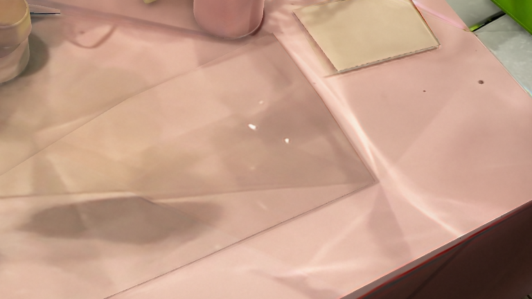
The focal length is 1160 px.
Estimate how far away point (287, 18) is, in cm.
117.4
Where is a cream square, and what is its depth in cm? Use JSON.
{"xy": [397, 26], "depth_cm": 117.2}
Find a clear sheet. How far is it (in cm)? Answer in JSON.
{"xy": [116, 216], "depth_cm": 102.2}
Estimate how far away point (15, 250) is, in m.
0.99
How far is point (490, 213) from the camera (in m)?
1.05
